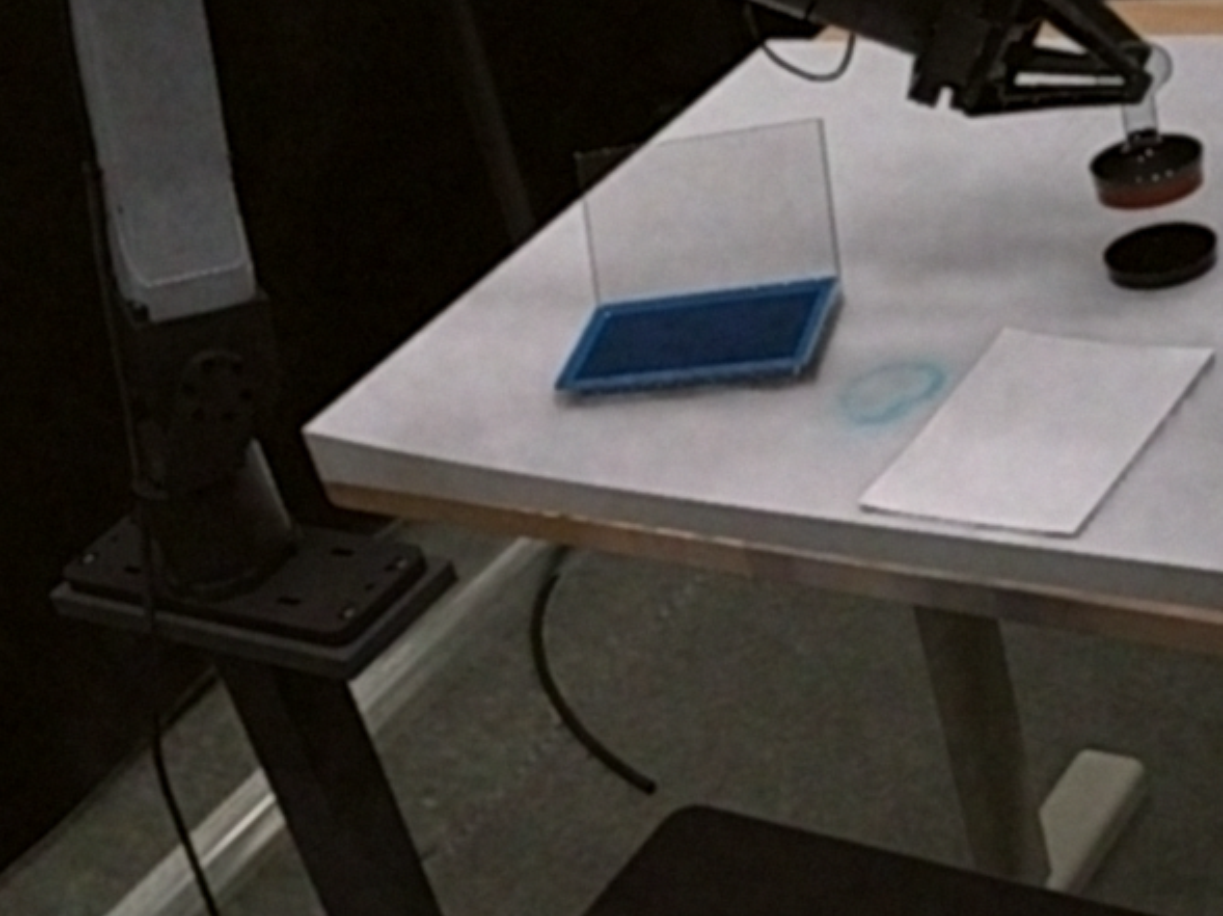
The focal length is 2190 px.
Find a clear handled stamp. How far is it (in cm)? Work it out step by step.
Position in the image: (1151, 169)
Endpoints: (1146, 39), (1146, 209)
Apparent span = 209 - 39 = 170 px
Actual span ≈ 7.7 cm
Depth = focal length × actual span / apparent span = 2190 × 7.7 / 170 = 99.2 cm
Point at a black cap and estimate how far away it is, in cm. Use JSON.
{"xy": [1176, 260], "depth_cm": 106.0}
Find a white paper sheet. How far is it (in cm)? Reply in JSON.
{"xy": [1055, 433], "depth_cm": 96.8}
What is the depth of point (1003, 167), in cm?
120.7
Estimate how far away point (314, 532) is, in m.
1.064
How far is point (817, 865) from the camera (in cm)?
105.6
